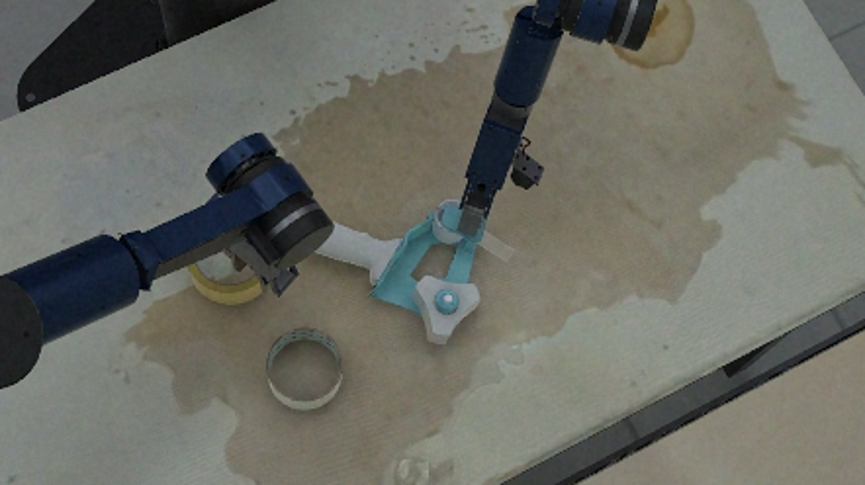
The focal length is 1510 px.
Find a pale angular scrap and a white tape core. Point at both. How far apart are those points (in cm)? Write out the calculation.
Pale angular scrap: at (415, 476), depth ≈ 161.1 cm
White tape core: at (276, 392), depth ≈ 160.4 cm
Difference across the image ≈ 17.3 cm
Depth difference = 161.1 − 160.4 = 0.7 cm
Total distance = √(difference across the image² + depth difference²) = √(17.3² + 0.7²) = 17.3 cm
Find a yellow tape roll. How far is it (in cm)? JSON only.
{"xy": [224, 292], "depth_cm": 162.2}
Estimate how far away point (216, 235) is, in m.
1.213
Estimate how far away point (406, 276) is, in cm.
168.3
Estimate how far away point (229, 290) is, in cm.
162.3
